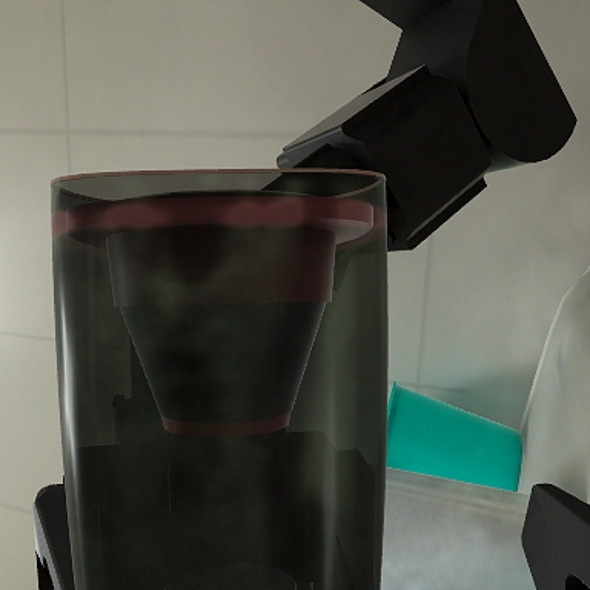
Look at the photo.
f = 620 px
how far left right up down to get on the spot at (527, 586)
Use centimeters. Just the number. Positive means left and down.
Answer:
(-18.5, 26.3)
What's the distance to the spot at (495, 567) from the camera position? Use centimeters. Just the number.
Answer:
41.5
pointing at the spot at (495, 567): required horizontal and vertical move
Use centimeters. Just the number. Use signs: + is left and down.
Answer:
(-16.8, 26.0)
Please tell me the depth of the handheld vacuum cleaner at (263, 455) as seen from the camera. Use centimeters. Just the number.
Answer:
13.3
How far ahead of your fingertips is the spot at (527, 586), counting only the way the gripper faces? Use centimeters. Just the number.
Answer:
20.1
how much to nudge the hand left or right for the handheld vacuum cleaner
Use centimeters. Just the number. Count left as positive.
Answer:
-0.3
